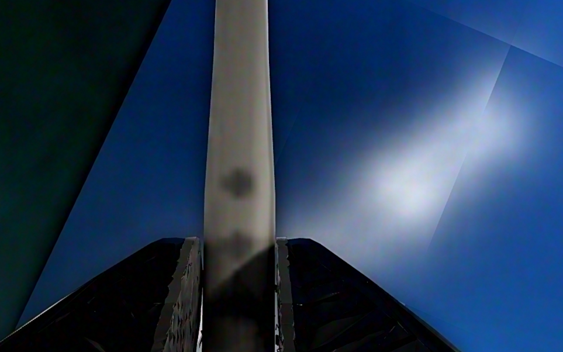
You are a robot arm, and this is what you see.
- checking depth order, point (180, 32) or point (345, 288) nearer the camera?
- Point (345, 288)
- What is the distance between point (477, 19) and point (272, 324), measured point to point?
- 2.6 inches
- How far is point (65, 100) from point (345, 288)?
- 2.7 inches
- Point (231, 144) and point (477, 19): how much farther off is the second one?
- 1.1 inches
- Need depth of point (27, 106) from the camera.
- 4.6 inches
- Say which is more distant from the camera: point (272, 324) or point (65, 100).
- Point (65, 100)
